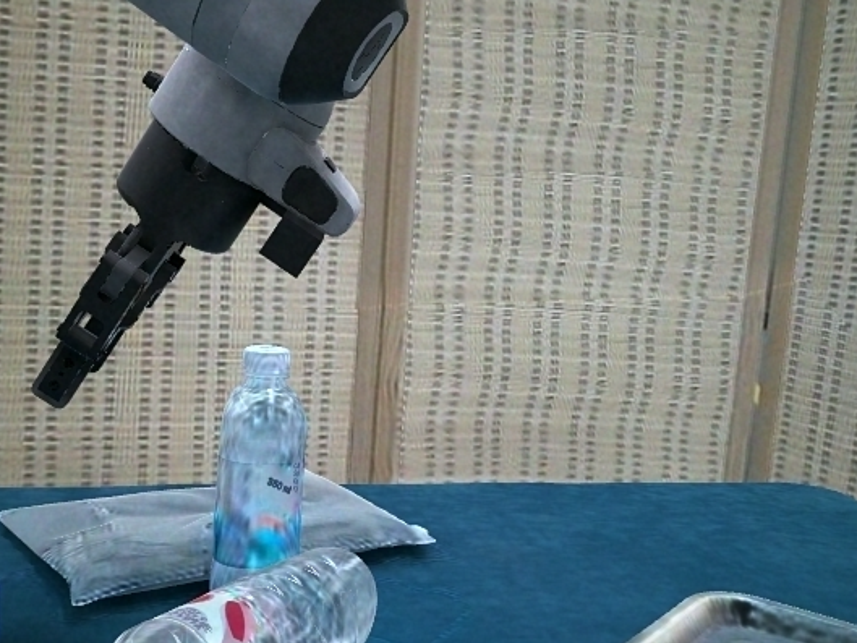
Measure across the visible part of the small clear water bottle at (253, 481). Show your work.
Real size ≈ 5.4 cm
Edge pixels: (217, 479), (302, 485)
Size in the image = √((302 - 217)² + (485 - 479)²) = 85 px
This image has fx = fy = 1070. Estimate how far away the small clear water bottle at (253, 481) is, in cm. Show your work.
Distance = focal length × real size / size in the image = 1070 × 5.4 / 85 = 68.0 cm
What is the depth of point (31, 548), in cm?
75.3
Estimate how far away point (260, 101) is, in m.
0.558
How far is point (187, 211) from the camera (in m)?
0.581
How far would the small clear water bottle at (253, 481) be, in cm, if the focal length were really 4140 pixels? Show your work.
Distance = focal length × real size / size in the image = 4140 × 5.4 / 85 = 263.0 cm
